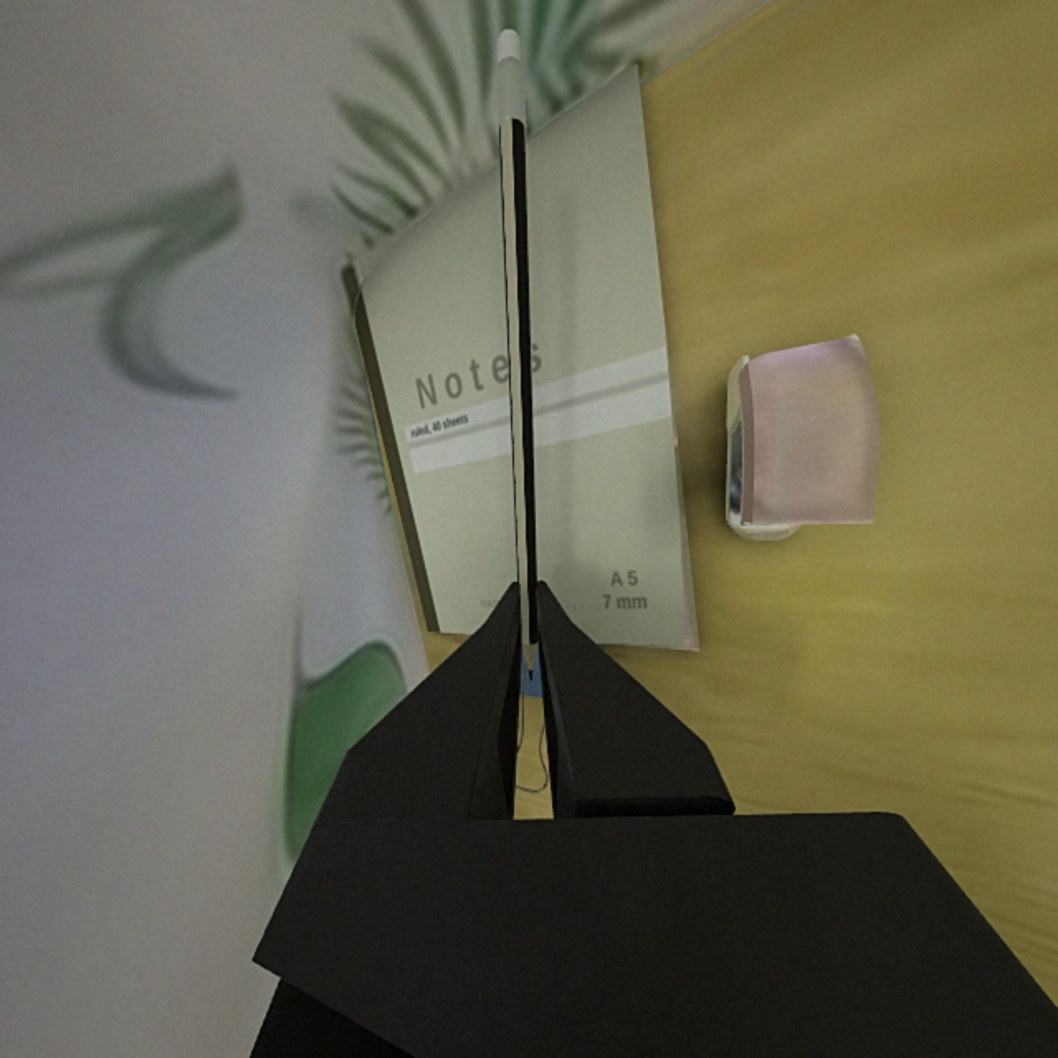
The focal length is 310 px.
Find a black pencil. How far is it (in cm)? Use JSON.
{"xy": [519, 392], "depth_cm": 9.5}
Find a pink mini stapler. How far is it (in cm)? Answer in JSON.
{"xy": [799, 463], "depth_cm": 7.4}
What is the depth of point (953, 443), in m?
0.094
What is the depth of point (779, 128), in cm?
9.7
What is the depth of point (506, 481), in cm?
15.4
